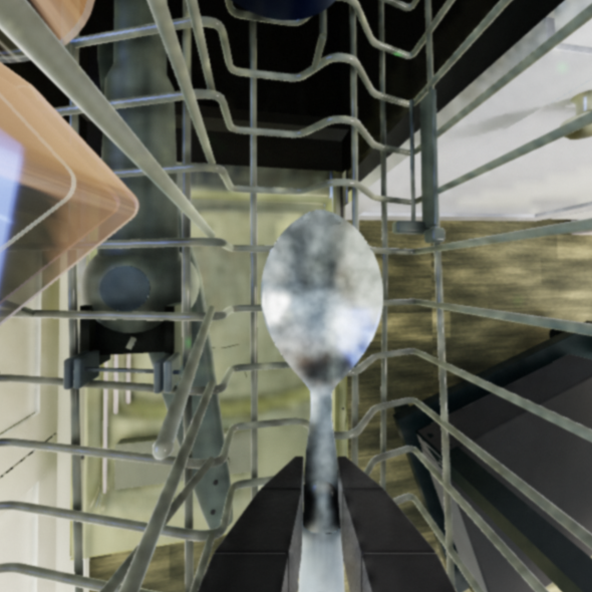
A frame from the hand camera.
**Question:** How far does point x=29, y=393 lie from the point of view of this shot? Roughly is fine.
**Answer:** About 58 cm.

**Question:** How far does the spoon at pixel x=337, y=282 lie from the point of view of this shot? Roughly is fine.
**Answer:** About 11 cm.

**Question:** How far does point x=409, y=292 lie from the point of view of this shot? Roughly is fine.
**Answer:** About 83 cm.

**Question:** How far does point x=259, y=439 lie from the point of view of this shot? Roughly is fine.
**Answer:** About 52 cm.

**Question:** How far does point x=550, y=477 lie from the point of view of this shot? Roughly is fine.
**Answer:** About 65 cm.

